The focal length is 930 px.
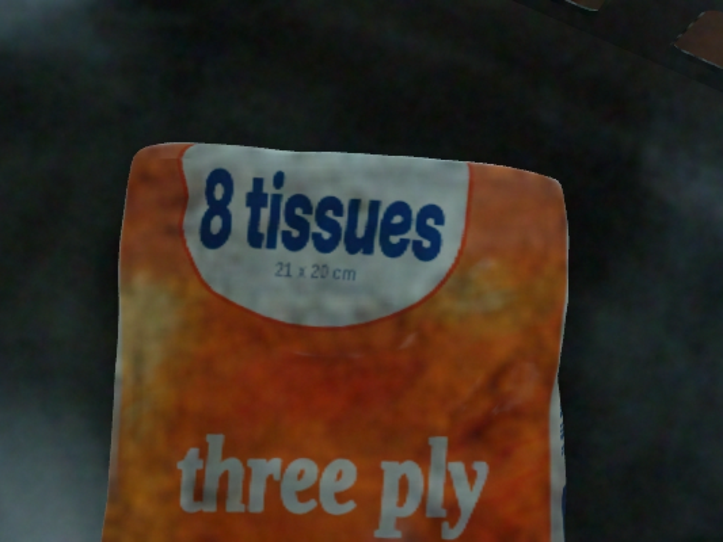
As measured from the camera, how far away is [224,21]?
136 millimetres

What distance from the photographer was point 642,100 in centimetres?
12.8

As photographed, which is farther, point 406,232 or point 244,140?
point 244,140

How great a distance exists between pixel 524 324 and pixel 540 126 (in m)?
0.04

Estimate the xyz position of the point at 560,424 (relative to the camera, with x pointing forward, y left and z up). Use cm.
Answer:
(11.3, -2.4, -1.9)

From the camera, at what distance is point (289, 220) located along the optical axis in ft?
0.36

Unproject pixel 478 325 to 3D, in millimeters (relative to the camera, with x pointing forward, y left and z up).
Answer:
(107, -13, -6)

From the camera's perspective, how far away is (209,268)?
0.359ft

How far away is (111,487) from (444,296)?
1.86 inches

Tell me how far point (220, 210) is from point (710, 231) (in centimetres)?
7.1

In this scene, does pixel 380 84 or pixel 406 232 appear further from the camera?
pixel 380 84

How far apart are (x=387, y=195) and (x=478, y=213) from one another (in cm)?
1.1

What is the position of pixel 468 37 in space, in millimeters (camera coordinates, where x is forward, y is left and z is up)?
(130, -15, 33)

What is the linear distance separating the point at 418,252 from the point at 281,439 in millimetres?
27

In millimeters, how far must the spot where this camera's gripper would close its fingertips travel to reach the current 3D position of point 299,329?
28

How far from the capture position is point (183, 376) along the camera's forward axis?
0.11 m

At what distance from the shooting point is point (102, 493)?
0.14 metres

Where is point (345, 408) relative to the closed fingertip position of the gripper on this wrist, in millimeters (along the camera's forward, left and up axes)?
(14, 4, 13)

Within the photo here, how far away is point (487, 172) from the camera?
0.11m

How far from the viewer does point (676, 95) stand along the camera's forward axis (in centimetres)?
12.4

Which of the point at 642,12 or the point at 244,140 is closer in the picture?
the point at 642,12

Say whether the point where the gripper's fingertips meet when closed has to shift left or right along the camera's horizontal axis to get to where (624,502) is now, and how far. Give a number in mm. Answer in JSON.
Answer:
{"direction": "right", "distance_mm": 36}

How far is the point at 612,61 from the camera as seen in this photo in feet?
0.41
